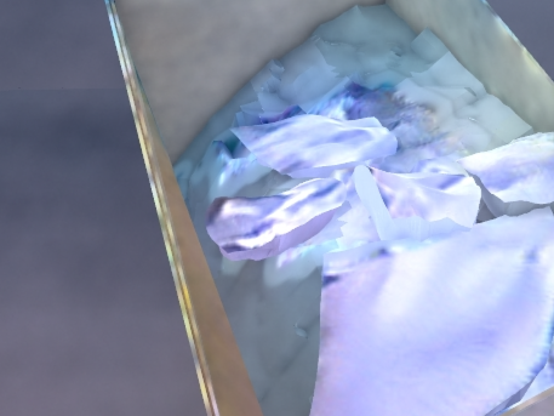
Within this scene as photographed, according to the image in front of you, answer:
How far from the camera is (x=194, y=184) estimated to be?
1025mm

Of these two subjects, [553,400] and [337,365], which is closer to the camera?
[553,400]

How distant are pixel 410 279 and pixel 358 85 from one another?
28.3cm

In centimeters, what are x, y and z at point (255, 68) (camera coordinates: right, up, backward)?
(-2.5, 16.0, -101.3)

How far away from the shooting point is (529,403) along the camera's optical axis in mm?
585

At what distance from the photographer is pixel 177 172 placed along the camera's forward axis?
106.6 cm

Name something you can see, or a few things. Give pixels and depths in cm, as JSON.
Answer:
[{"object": "pale irregular flat shard", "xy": [320, 142], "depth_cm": 85.0}, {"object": "pale lavender sheet", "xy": [394, 391], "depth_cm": 66.7}]

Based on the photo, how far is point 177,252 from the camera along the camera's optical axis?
0.66 metres

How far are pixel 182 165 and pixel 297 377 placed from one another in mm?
361

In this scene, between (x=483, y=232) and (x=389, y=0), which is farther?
(x=389, y=0)

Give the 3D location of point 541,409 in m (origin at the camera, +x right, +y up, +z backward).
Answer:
(0.174, -0.133, -0.584)

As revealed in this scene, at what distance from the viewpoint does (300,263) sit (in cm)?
80.9

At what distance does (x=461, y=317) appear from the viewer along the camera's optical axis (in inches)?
27.24

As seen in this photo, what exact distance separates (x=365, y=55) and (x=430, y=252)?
1.034 feet

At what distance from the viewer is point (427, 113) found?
34.01 inches

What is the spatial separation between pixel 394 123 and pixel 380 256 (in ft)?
0.67

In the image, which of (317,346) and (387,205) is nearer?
(387,205)

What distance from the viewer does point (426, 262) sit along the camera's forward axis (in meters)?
0.71
